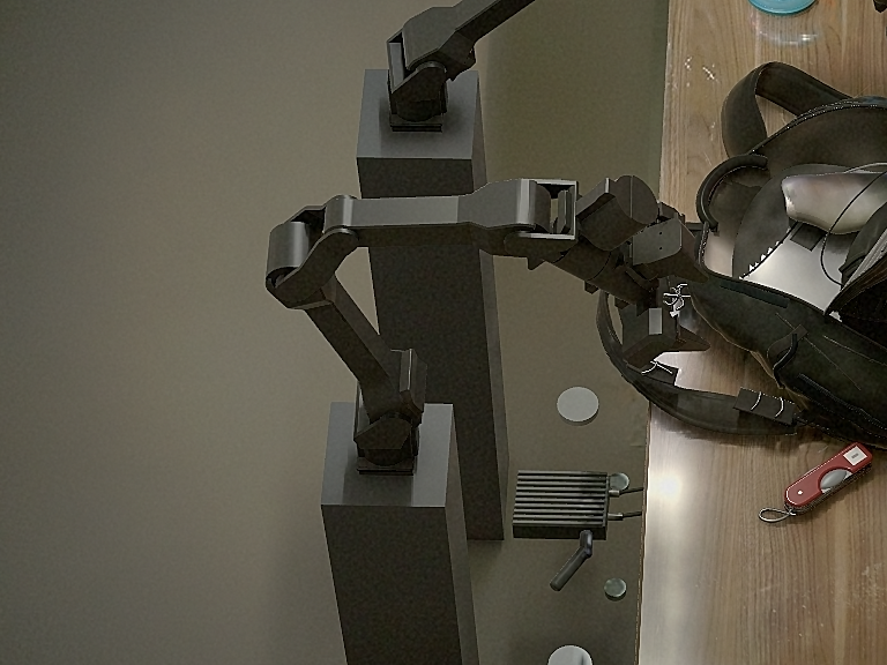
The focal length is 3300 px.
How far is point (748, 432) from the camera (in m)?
3.723
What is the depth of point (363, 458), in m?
3.717
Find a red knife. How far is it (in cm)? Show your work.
Location: (858, 465)
Edges: (763, 521), (868, 451)
Size in the image = √((868 − 763)² + (521 − 451)²) = 126 px
Real size ≈ 14.3 cm
Depth = focal length × real size ÷ size in the image = 3300 × 14.3 ÷ 126 = 374.5 cm
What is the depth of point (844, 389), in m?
3.678
